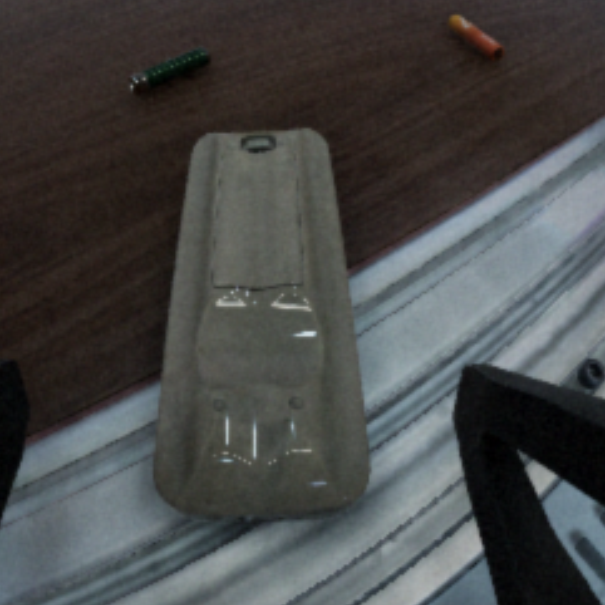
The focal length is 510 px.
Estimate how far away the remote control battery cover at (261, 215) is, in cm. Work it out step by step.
True size: about 2.3 cm
Edge pixels: (218, 215), (298, 215)
Size in pixels = 298 - 218 = 80 px
Depth = focal length * true size / size in pixels = 510 * 2.3 / 80 = 14.7 cm
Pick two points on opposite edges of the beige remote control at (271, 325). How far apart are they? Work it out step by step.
True size: about 4.8 cm
Edge pixels: (168, 325), (353, 325)
Size in pixels = 353 - 168 = 185 px
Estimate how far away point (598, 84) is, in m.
0.244
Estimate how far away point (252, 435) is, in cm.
10.2
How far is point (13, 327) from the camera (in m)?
0.148
